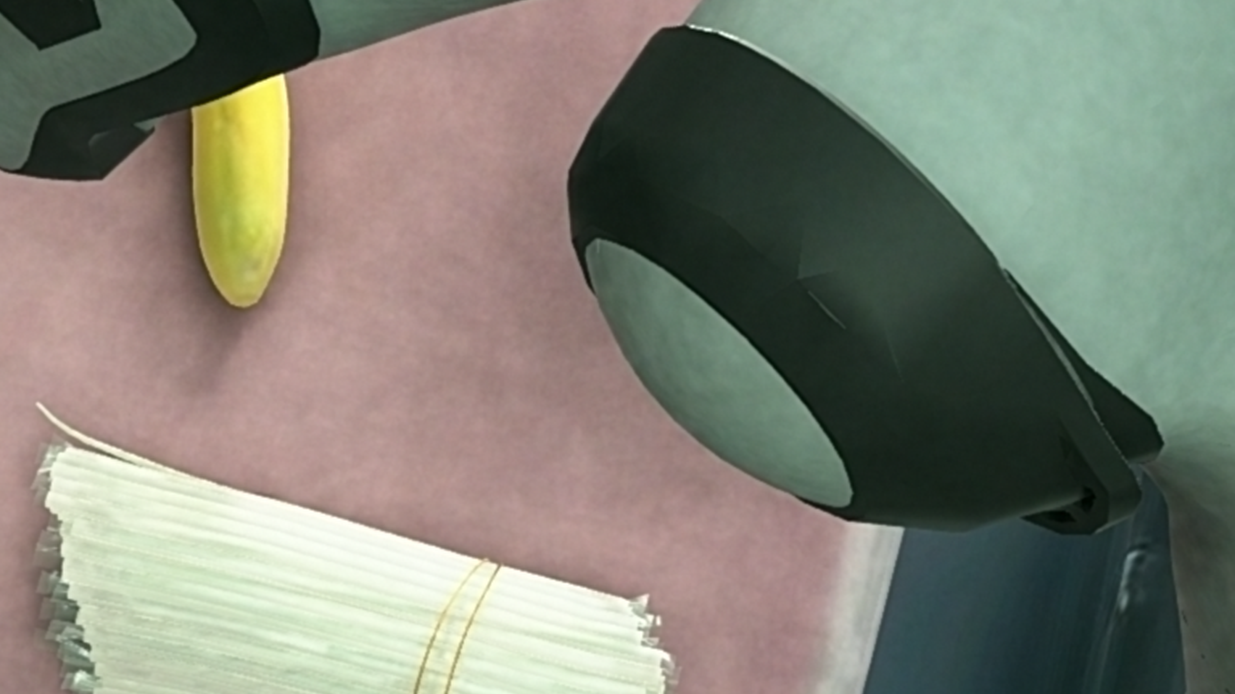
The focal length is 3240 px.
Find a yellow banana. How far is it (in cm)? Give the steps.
Position in the image: (224, 134)
Opposite edges: (193, 192), (286, 190)
Apparent size = sqrt((286 - 193)^2 + (192 - 190)^2) = 93 px
True size ≈ 3.6 cm
Distance from the camera = focal length * true size / apparent size = 3240 * 3.6 / 93 = 125.4 cm
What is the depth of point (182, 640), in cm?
117.7
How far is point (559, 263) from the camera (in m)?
1.274
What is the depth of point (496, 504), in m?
1.240
